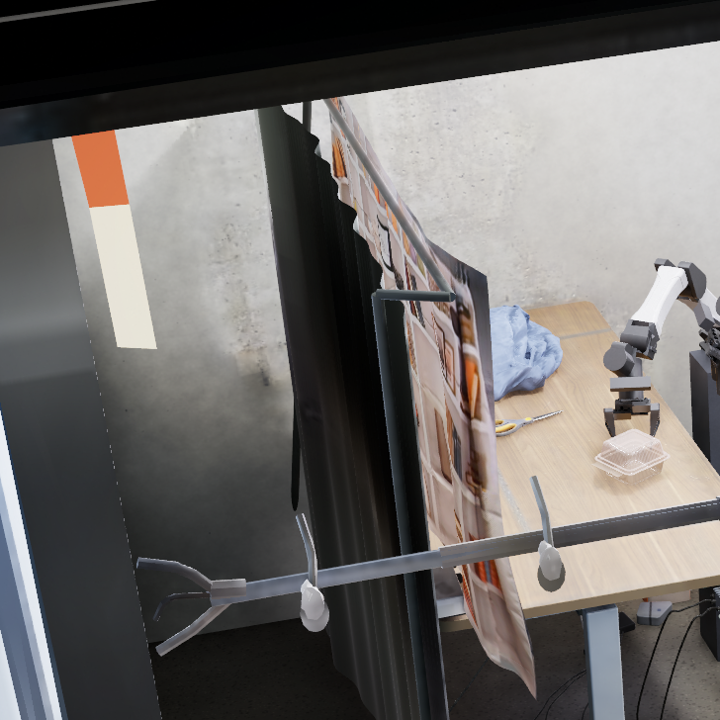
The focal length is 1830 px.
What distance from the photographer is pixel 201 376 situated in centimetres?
502.8

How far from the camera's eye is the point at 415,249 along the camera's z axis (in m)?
3.321

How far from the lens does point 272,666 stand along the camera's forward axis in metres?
5.171

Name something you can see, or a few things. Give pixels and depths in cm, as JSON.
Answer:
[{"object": "clear clamshell container", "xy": [634, 463], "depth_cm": 407.7}]

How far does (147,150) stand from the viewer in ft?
15.630

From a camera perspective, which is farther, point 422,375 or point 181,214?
point 181,214

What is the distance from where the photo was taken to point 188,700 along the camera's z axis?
5.061 m

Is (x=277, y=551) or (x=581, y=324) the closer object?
(x=581, y=324)

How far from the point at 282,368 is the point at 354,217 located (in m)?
1.468

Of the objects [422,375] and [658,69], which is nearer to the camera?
[422,375]

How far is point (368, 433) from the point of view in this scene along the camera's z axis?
12.773 ft

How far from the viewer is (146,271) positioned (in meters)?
4.891

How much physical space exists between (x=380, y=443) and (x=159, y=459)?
1542 mm

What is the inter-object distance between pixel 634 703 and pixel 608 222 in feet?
4.250

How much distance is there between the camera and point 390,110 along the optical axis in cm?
480.7

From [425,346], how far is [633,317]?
2.672ft

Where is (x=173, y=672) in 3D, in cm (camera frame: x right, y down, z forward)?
(-52.9, 88.5, 519.8)

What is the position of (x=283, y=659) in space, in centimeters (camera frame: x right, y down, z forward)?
(-21.7, 84.8, 519.6)
